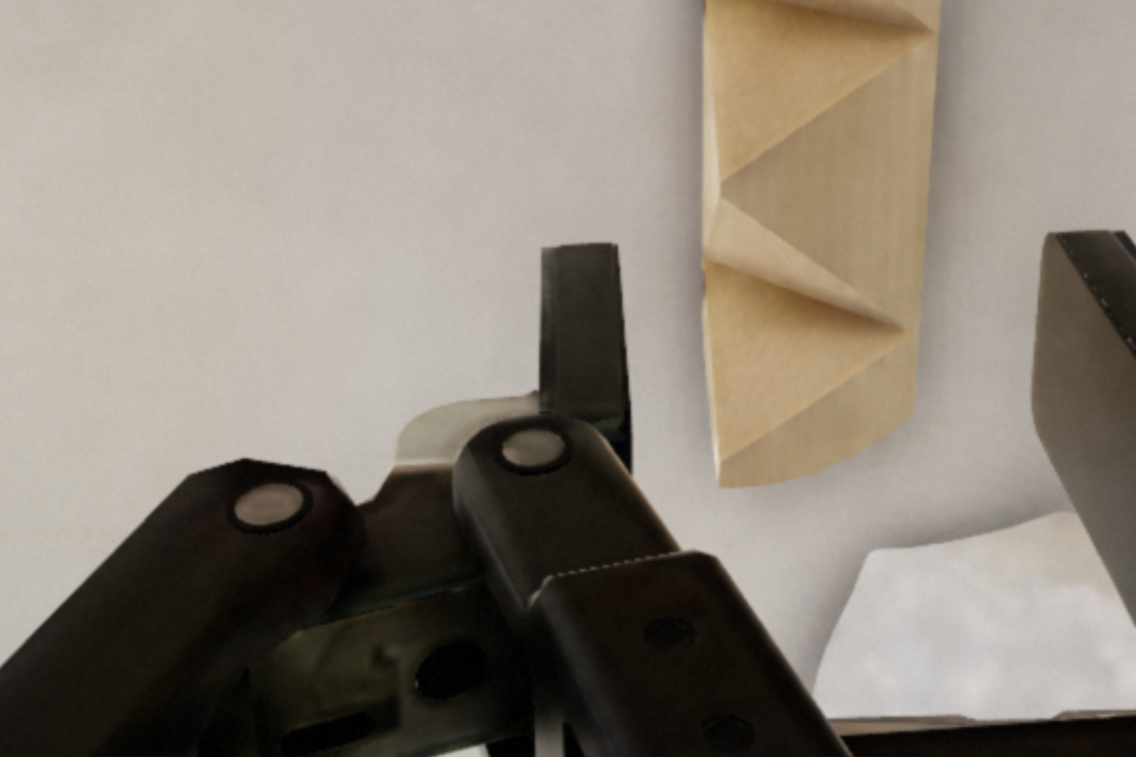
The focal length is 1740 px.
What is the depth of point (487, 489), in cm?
12.0
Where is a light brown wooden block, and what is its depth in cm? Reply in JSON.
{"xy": [845, 269], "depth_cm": 19.1}
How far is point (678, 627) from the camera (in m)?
0.098
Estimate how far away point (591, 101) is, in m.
0.208
